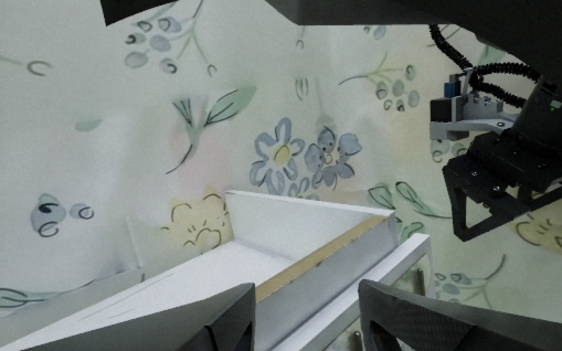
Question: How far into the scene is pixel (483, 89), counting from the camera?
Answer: Around 29.7 cm.

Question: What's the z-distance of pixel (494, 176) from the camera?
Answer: I'd estimate 24.7 cm.

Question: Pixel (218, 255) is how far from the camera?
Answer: Estimated at 36.8 cm.

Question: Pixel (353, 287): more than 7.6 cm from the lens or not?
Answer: yep

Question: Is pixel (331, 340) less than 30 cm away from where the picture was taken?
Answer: yep

